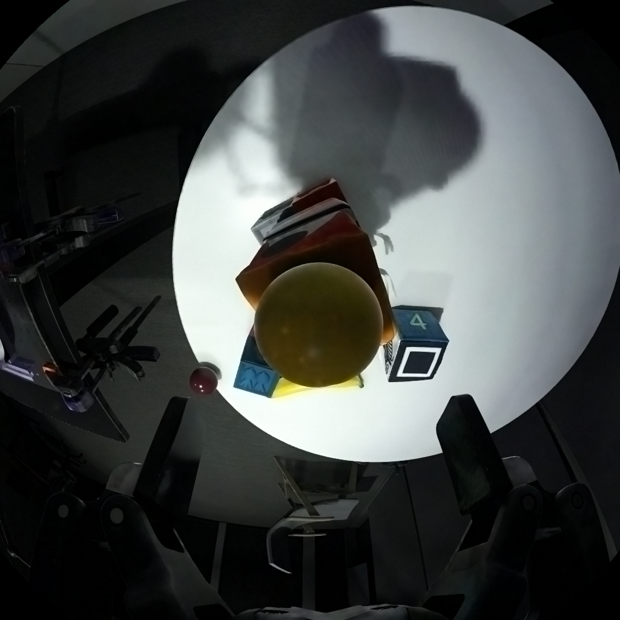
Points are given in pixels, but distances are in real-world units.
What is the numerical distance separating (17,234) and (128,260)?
1.08 meters

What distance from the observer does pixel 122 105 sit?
0.72m

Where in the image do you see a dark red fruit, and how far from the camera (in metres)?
(204,385), 0.434 metres

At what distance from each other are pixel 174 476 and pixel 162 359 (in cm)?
166.8

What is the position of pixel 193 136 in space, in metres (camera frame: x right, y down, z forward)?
(-0.421, -0.626, 0.773)

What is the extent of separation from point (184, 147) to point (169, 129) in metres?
0.18

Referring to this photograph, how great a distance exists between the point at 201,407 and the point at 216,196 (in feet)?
5.71

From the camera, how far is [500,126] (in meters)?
0.25

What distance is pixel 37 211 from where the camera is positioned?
917 mm

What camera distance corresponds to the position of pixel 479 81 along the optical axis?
0.710 ft

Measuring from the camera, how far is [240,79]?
2.399 feet

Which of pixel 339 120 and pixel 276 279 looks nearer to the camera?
pixel 276 279

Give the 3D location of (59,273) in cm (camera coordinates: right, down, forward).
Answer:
(-42.7, -6.1, 31.8)

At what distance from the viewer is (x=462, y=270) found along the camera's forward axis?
36.7 centimetres

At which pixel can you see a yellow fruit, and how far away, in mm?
(316,329), 101 mm

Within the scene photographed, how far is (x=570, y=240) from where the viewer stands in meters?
0.32

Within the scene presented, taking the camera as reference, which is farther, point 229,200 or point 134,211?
point 134,211

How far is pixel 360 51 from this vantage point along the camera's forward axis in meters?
0.21

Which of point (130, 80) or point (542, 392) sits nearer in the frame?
point (542, 392)
